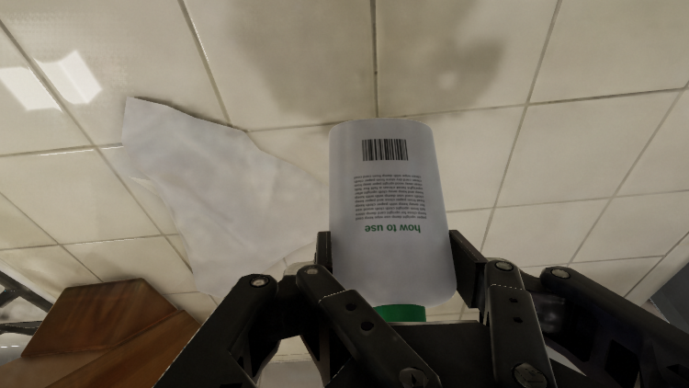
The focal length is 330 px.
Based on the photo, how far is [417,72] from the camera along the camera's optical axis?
0.22 m

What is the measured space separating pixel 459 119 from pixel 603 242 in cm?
25.3

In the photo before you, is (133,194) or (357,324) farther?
(133,194)

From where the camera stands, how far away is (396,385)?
68 millimetres

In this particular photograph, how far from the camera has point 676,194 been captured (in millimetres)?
311

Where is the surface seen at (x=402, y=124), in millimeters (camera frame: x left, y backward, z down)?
(-32, -177, -37)

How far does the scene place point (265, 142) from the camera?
0.26 metres

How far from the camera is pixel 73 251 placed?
350 mm

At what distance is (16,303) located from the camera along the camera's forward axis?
0.48m

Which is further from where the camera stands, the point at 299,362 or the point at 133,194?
the point at 299,362

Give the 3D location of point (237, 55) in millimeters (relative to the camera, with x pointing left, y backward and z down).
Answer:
(69, -212, -89)

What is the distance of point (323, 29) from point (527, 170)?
20.8 cm

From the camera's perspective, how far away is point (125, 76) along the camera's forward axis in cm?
22.0

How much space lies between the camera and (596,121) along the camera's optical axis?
9.95 inches

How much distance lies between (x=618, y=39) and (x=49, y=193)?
457 mm

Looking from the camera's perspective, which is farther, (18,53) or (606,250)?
(606,250)

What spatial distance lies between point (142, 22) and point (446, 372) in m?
0.24
